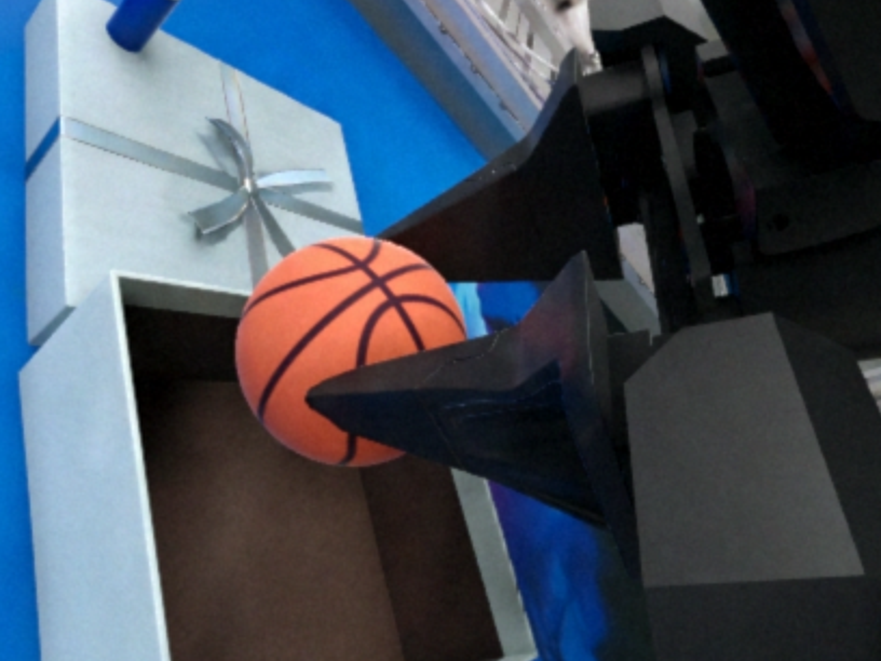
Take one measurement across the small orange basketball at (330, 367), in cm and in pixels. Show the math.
Actual size: about 5.6 cm
Edge pixels: (287, 447), (397, 246)
Apparent size = sqrt((397 - 287)^2 + (447 - 246)^2) = 229 px
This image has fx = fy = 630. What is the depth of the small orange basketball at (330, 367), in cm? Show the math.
Distance = focal length * actual size / apparent size = 630 * 5.6 / 229 = 15.4 cm
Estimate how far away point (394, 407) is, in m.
0.127
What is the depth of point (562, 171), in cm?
16.0
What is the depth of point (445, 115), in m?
0.569
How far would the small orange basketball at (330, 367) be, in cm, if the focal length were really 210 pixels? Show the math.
Distance = focal length * actual size / apparent size = 210 * 5.6 / 229 = 5.1 cm
